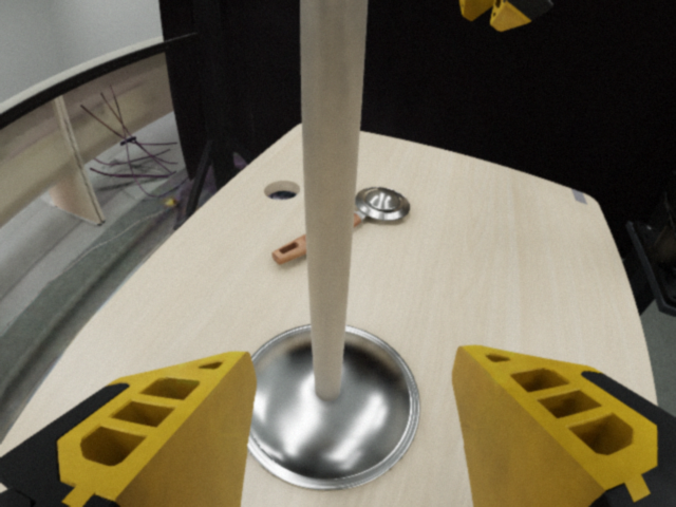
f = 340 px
Question: Which one is farther, camera-wise: the wooden handled utensil at pixel 388,195 or point 398,413?
a. the wooden handled utensil at pixel 388,195
b. point 398,413
Answer: a

Question: How far away from the viewer does point 583,311 sit?
a. 12.9 in
b. 21.5 in
Answer: a

Question: I need to know which is nearer the camera, point 342,211 or point 625,317.
a. point 625,317
b. point 342,211
Answer: b

Question: Tell me the distance between point 398,413 and point 337,185.
a. 7.9 in
b. 36.9 in
c. 17.0 in
d. 80.2 in
Answer: a

Question: How far away from the viewer does point 337,185 sit?
a. 8.0 in
b. 26.7 in
c. 4.4 in
d. 14.6 in
Answer: c

Question: What's the depth to point 177,315?
a. 50.5 in
b. 24.7 in
c. 12.1 in
Answer: c

Question: What depth would a depth sensor at the camera report for point 345,144?
a. 2.6 in
b. 1.1 in
c. 1.7 in
d. 4.0 in
Answer: d

